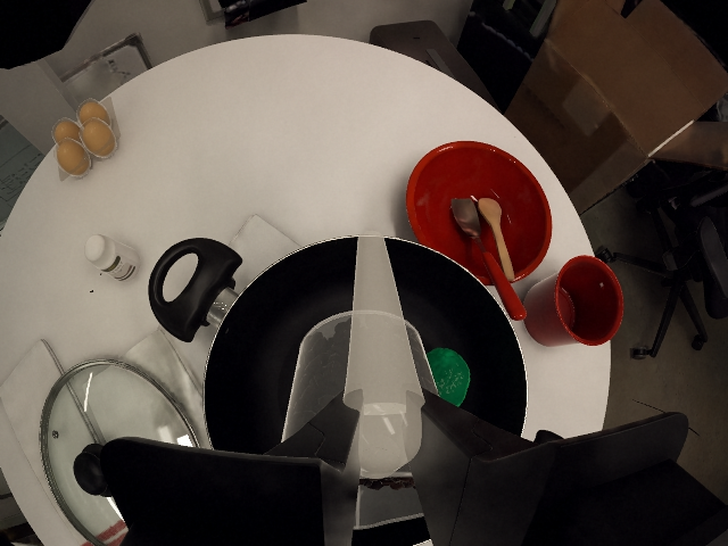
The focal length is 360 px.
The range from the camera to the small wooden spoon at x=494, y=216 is 371 mm.
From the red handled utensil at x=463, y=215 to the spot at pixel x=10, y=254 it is 644 mm.
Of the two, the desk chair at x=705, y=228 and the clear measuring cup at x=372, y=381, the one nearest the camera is the clear measuring cup.
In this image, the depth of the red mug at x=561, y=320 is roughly 288 mm.
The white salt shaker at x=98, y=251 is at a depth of 290 mm.
